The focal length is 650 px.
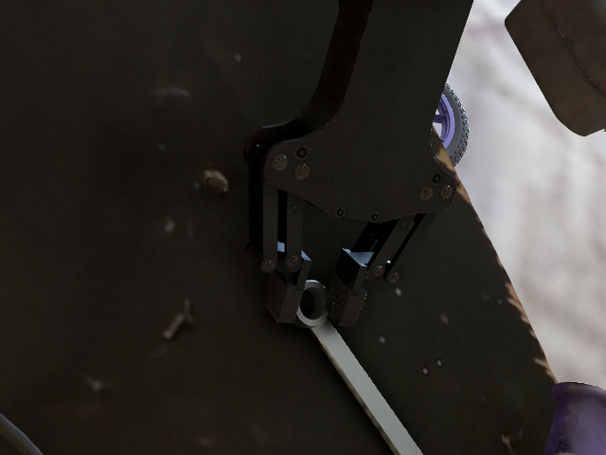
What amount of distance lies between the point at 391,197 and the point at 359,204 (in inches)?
0.58

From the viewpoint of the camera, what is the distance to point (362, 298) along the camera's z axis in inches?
11.34

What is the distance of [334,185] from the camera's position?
0.256 meters

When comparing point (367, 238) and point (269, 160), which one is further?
point (367, 238)

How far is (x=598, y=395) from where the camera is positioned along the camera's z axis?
29.5 cm

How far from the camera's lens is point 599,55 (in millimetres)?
137

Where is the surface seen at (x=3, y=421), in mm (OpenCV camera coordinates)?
(-83, 53, 180)

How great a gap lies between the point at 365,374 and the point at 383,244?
0.062 m

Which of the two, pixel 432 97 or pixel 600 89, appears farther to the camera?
pixel 432 97

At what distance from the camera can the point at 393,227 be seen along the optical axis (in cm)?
28.0

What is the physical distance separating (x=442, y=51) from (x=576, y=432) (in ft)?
0.578

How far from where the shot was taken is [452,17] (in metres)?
0.248

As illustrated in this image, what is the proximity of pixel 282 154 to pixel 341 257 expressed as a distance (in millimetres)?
72

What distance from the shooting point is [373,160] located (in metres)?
0.259

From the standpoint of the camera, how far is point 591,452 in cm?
28.3

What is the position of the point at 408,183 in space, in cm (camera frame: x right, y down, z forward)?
(4.4, -1.8, 27.0)

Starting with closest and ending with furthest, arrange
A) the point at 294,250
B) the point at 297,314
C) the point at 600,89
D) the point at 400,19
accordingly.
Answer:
the point at 600,89 < the point at 400,19 < the point at 294,250 < the point at 297,314
